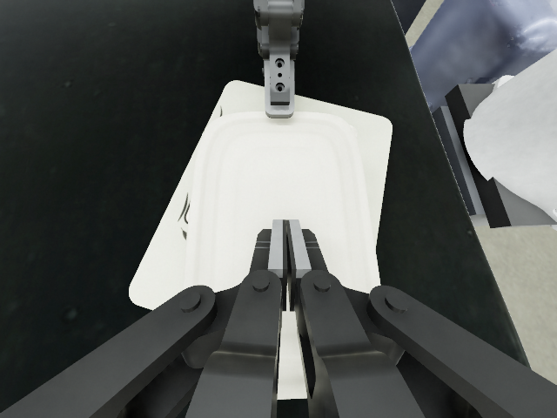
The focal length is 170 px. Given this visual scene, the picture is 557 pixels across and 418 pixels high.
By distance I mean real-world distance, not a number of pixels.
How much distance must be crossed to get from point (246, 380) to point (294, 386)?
9.8 centimetres

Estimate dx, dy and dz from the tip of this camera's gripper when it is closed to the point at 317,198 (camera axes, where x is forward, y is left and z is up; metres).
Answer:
(0.031, -0.023, 0.025)

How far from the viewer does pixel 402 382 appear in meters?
0.027

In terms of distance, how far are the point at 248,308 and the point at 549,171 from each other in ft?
0.878

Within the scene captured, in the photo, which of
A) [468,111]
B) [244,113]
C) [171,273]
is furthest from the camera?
[468,111]

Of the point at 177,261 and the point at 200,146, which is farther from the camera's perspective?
the point at 177,261

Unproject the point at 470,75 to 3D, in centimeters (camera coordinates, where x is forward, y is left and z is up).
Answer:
(28.4, -32.0, 22.3)

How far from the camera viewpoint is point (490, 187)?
0.175m

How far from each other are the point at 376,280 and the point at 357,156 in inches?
3.41

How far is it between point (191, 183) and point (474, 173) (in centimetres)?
30.8

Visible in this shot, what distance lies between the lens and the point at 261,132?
129 millimetres

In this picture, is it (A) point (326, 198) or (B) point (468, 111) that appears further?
(B) point (468, 111)

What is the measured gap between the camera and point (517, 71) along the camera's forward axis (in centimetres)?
25.7

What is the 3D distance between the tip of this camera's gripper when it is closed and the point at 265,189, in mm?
46

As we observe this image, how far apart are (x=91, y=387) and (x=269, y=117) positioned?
0.481 feet

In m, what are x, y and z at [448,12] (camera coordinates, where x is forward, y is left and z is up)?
(0.308, -0.308, 0.355)

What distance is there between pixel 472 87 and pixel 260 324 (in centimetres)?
33.2

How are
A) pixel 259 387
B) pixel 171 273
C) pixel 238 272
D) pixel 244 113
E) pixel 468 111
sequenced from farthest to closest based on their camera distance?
pixel 468 111 → pixel 171 273 → pixel 244 113 → pixel 238 272 → pixel 259 387

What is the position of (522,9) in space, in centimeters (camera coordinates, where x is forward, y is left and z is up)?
(22.9, -32.8, 26.9)

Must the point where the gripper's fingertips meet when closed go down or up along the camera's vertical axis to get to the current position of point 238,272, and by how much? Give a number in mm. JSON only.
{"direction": "down", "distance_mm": 23}

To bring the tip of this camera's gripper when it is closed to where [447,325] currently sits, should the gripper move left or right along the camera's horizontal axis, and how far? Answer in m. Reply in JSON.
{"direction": "right", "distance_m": 0.036}

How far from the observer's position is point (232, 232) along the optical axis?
0.368ft

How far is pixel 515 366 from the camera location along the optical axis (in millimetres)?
33

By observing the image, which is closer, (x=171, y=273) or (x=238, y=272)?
(x=238, y=272)

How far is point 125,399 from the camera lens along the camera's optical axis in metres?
0.031

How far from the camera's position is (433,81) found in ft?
1.129

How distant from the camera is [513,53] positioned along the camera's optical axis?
0.786 ft
